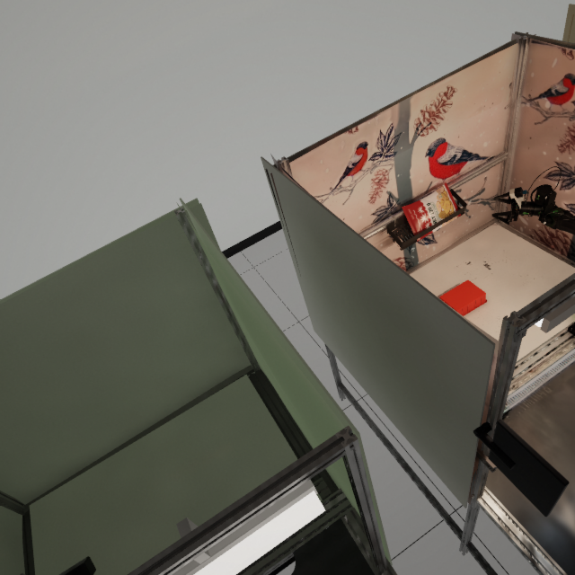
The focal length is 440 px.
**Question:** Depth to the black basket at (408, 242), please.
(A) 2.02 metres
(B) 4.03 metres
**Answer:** (A)

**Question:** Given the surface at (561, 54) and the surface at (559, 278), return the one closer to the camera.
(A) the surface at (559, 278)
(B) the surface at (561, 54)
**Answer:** (B)

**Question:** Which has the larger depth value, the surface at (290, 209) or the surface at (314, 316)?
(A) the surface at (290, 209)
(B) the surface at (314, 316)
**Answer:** (B)

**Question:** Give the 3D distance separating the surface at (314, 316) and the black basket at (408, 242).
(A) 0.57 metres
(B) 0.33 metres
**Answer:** (A)

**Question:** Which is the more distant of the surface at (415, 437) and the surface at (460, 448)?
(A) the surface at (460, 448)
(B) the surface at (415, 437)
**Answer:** (B)

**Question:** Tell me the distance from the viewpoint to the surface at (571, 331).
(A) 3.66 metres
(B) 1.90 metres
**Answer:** (B)

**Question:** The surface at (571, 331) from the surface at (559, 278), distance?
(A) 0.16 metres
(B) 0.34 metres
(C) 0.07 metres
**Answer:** (B)

